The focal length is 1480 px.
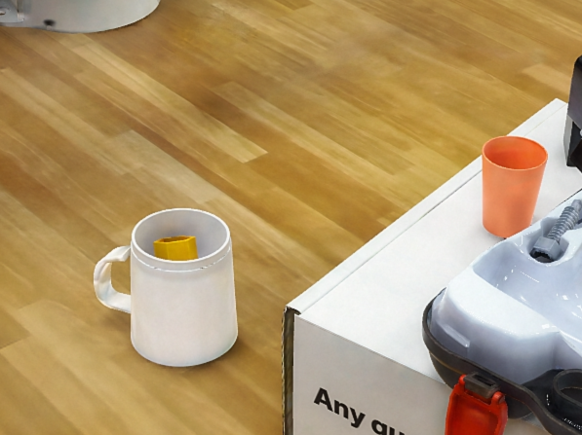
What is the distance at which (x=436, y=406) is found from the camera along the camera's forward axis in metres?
0.805

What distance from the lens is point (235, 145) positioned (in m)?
1.223

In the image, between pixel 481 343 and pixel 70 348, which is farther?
pixel 70 348

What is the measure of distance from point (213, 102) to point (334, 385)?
485mm

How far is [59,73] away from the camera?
4.356ft

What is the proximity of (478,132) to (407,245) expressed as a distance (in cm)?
36.3

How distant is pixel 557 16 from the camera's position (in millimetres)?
1436

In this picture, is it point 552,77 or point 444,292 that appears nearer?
point 444,292

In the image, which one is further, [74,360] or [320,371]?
[74,360]

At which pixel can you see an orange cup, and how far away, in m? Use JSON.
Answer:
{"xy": [519, 193], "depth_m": 0.887}

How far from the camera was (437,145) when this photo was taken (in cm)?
122.6

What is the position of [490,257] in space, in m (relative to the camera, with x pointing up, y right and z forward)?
(-0.022, 0.108, 0.799)

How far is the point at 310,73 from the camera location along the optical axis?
4.368ft

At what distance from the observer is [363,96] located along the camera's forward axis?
4.250ft

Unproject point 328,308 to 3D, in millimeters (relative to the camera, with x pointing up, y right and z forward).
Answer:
(-52, 21, 849)

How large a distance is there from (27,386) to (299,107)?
41.8 cm

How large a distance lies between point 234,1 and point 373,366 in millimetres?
708

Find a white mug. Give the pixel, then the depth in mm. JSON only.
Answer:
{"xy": [173, 301], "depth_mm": 951}

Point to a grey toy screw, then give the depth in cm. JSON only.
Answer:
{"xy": [565, 223], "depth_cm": 82.4}

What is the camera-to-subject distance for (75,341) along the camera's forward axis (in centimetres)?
100.3
